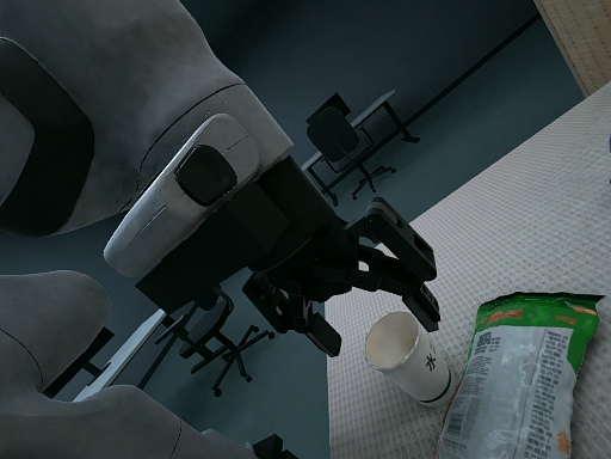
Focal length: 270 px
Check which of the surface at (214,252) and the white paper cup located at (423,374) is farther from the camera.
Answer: the white paper cup located at (423,374)
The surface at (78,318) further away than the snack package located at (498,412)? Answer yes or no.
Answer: yes
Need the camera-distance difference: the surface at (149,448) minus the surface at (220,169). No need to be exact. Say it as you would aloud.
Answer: six inches
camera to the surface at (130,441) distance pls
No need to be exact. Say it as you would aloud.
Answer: eleven inches
